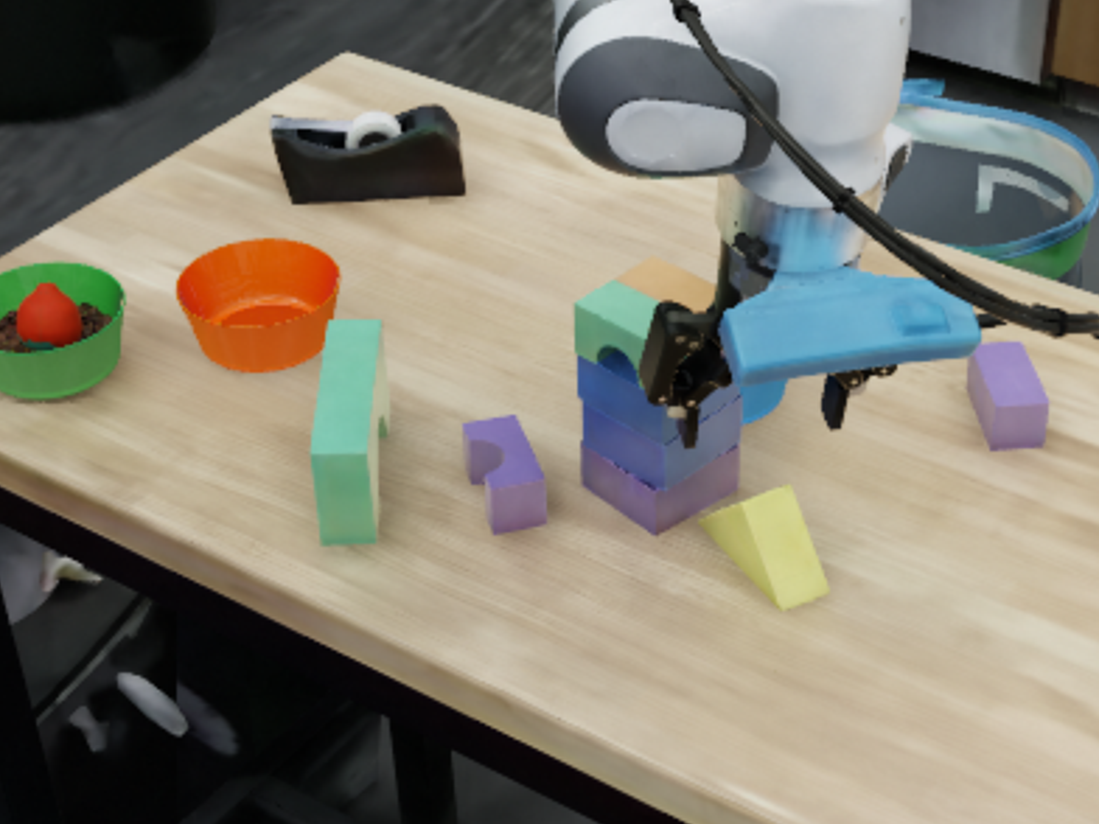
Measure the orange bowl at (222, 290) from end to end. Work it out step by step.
True size ~ 11.8 cm
Endpoints: (182, 305), (336, 305)
Size in the image = 336 - 182 = 154 px
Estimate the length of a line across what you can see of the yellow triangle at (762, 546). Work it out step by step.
True size ~ 7.3 cm
Endpoints: (744, 501), (787, 610)
Size in the image = sqrt((787 - 744)**2 + (610 - 501)**2) = 117 px
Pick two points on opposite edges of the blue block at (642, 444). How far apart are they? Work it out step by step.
True size ~ 10.1 cm
Endpoints: (586, 447), (739, 441)
Size in the image = sqrt((739 - 586)**2 + (447 - 441)**2) = 153 px
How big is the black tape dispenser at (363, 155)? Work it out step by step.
True size ~ 14.8 cm
Endpoints: (277, 162), (462, 148)
Size in the image = sqrt((462 - 277)**2 + (162 - 148)**2) = 186 px
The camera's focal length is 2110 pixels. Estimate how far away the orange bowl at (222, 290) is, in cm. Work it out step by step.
Distance = focal length * true size / size in the image = 2110 * 11.8 / 154 = 161.7 cm
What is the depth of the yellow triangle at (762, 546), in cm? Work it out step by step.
Distance = focal length * true size / size in the image = 2110 * 7.3 / 117 = 131.6 cm
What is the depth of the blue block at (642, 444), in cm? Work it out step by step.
Distance = focal length * true size / size in the image = 2110 * 10.1 / 153 = 139.3 cm
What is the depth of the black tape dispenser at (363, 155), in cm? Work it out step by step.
Distance = focal length * true size / size in the image = 2110 * 14.8 / 186 = 167.9 cm
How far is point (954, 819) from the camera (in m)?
1.186
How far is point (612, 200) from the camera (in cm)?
171.8
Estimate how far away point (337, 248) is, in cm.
166.7
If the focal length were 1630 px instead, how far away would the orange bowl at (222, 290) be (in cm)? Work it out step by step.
Distance = focal length * true size / size in the image = 1630 * 11.8 / 154 = 124.9 cm
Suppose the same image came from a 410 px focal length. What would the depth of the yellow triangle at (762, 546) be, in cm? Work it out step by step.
Distance = focal length * true size / size in the image = 410 * 7.3 / 117 = 25.6 cm
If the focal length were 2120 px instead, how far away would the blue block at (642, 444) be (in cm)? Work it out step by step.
Distance = focal length * true size / size in the image = 2120 * 10.1 / 153 = 139.9 cm
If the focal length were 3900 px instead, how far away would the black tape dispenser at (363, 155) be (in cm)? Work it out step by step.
Distance = focal length * true size / size in the image = 3900 * 14.8 / 186 = 310.3 cm
